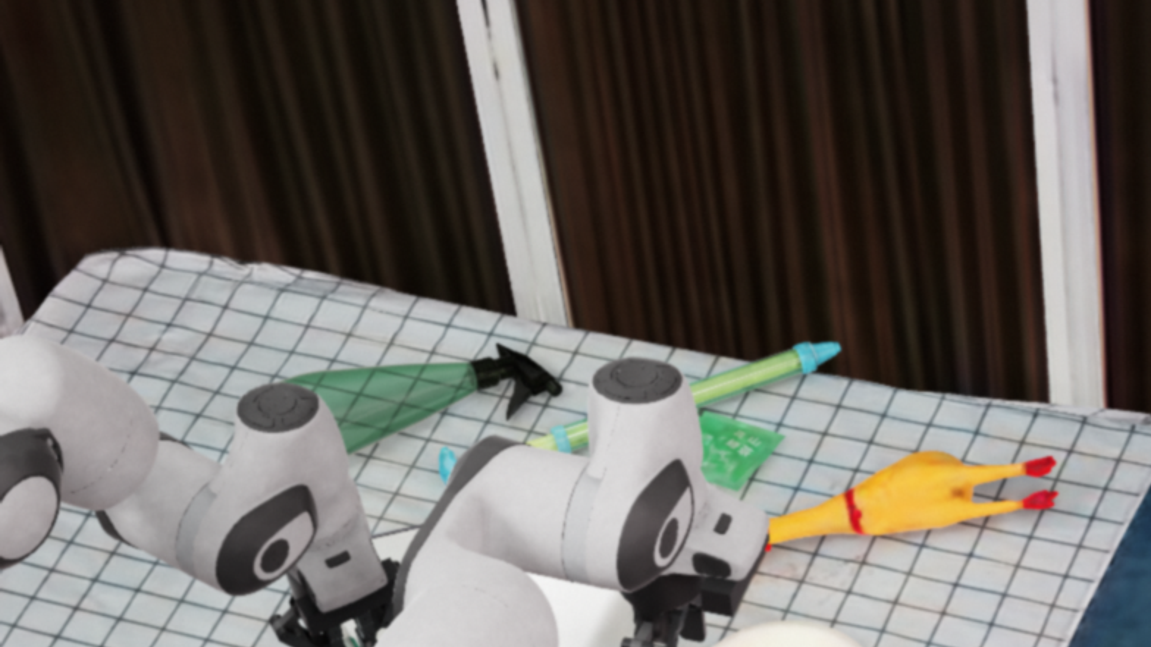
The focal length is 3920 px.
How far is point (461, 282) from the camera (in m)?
4.441
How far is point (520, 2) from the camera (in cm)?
415.0
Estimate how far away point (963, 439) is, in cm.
379.1
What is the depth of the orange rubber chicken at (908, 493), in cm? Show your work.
True size ≈ 6.9 cm
Opposite edges: (904, 457), (914, 530)
Size in pixels = √((914 - 904)² + (530 - 457)²) = 74 px
Distance = focal length · true size / size in pixels = 3920 · 6.9 / 74 = 365.5 cm
